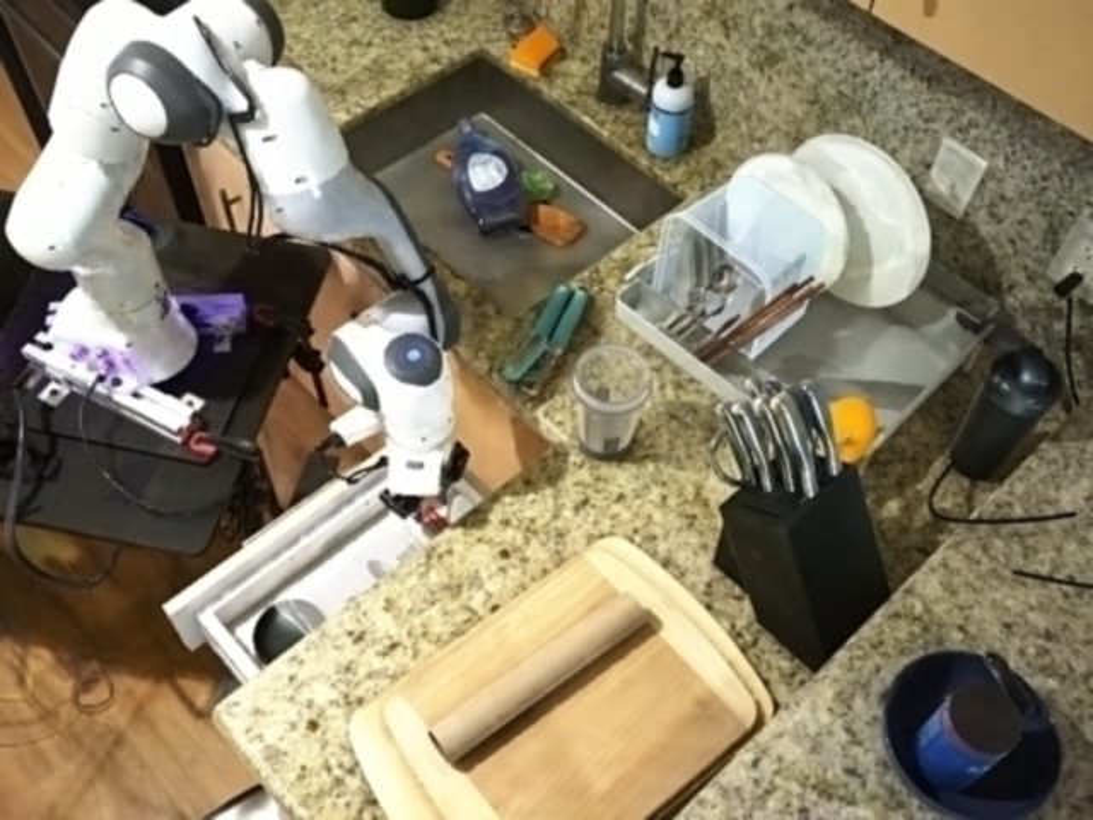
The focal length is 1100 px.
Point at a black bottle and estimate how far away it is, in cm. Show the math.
Position in the image: (1027, 385)
Edge pixels: (978, 392), (1029, 435)
Size in the image = √((1029 - 978)² + (435 - 392)²) = 67 px
Actual size ≈ 8.4 cm
Distance from the camera = focal length × actual size / size in the image = 1100 × 8.4 / 67 = 137.9 cm
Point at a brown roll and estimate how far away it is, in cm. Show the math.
Position in the image: (460, 730)
Edge pixels: (437, 748), (638, 602)
Size in the image = √((638 - 437)² + (748 - 602)²) = 248 px
Actual size ≈ 28.7 cm
Distance from the camera = focal length × actual size / size in the image = 1100 × 28.7 / 248 = 127.3 cm
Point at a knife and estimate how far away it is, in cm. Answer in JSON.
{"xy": [812, 404], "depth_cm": 120.7}
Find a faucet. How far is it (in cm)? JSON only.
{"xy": [613, 79], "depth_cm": 186.8}
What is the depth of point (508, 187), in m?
1.944
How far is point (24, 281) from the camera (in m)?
1.814
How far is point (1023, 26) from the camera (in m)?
1.011
